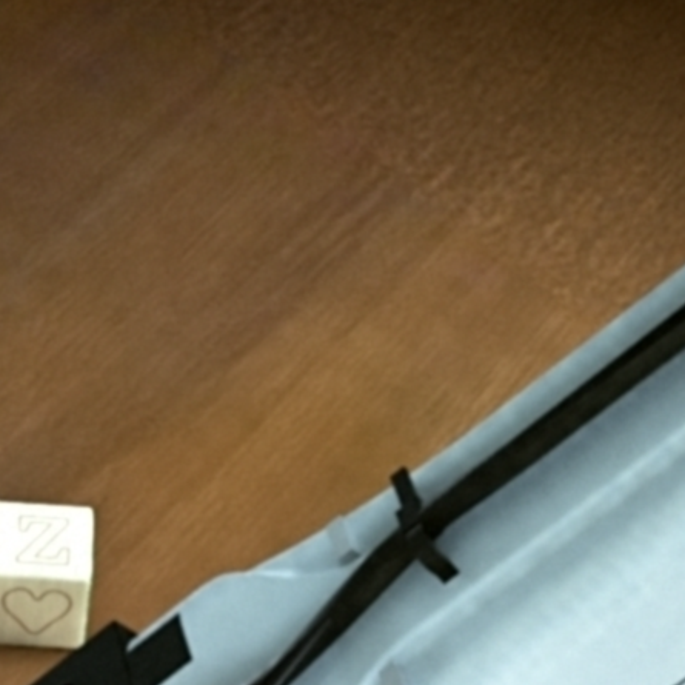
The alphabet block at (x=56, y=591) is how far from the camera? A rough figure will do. about 91 cm
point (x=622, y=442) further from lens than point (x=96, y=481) no
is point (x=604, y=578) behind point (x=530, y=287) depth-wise no
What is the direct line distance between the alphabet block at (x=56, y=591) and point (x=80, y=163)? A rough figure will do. about 24 cm
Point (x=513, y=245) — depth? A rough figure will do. about 110 cm
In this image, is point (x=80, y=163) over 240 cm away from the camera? no
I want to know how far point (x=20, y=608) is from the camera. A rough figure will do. about 91 cm
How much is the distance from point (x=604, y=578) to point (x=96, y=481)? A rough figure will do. about 55 cm
